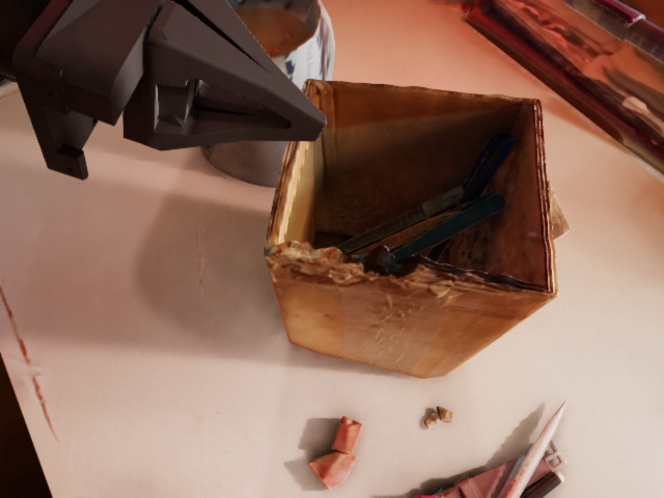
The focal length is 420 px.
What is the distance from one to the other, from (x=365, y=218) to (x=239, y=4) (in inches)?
8.37

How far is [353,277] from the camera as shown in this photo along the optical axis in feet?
0.642

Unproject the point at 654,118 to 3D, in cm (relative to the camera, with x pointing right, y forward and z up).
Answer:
(31.2, 41.0, 12.6)

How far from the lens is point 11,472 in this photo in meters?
0.931

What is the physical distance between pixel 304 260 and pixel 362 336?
3.77 inches

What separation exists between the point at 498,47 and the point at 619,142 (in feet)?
0.564

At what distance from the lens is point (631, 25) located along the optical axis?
18.7 centimetres

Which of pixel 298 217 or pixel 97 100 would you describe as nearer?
pixel 97 100

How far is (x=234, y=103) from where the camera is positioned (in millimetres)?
202

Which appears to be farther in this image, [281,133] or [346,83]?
[346,83]

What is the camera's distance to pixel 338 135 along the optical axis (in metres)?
0.262

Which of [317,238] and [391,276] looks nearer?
[391,276]

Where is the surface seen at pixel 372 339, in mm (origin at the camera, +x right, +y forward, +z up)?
(26, 266, -57)

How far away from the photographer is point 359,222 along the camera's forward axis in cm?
34.7

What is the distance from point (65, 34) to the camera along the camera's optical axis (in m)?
0.131

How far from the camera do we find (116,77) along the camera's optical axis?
13.2 centimetres

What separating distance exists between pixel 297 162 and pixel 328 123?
3.8cm
